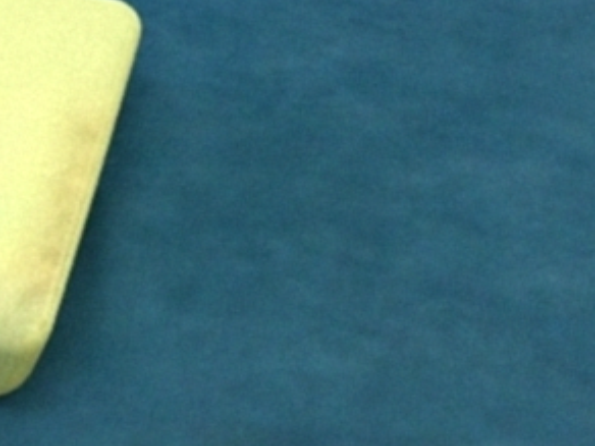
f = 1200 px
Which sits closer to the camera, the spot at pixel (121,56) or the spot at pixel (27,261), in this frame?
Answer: The spot at pixel (27,261).
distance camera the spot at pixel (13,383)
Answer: 21.5 centimetres.
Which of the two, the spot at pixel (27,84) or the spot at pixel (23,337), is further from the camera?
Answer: The spot at pixel (27,84).
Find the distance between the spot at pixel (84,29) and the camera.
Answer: 25.9 centimetres.
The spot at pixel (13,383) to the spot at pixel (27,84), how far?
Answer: 6.5 centimetres.
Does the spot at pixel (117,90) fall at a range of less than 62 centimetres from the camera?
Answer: Yep.
